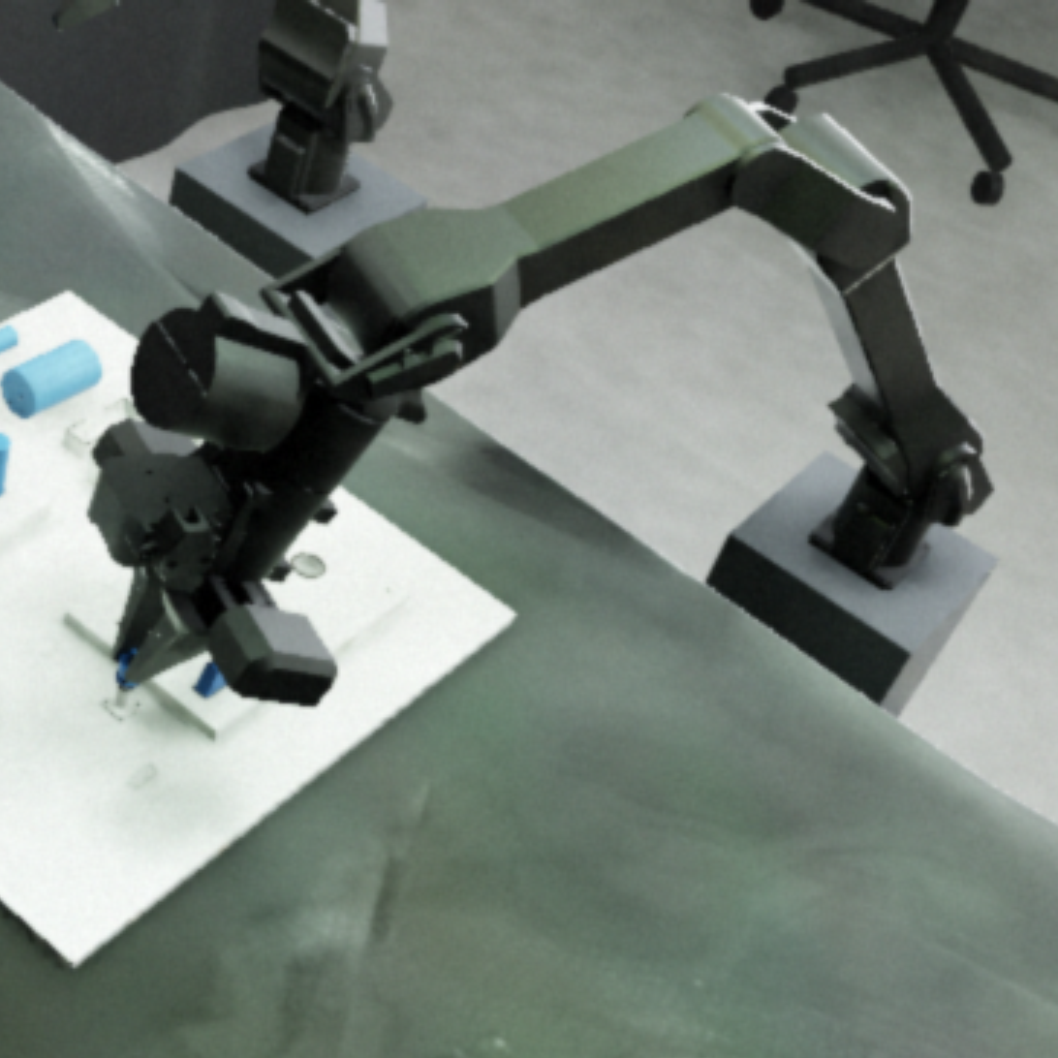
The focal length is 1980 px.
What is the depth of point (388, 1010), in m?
0.983
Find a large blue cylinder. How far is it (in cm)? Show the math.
Location: (39, 388)
Endpoints: (3, 400), (98, 356)
Span in pixels = sqrt((98 - 3)**2 + (400 - 356)**2) = 105 px
Actual span ~ 6.6 cm
Depth = focal length * actual span / span in pixels = 1980 * 6.6 / 105 = 124.5 cm
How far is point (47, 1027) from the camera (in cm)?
93.5
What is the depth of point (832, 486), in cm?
136.7
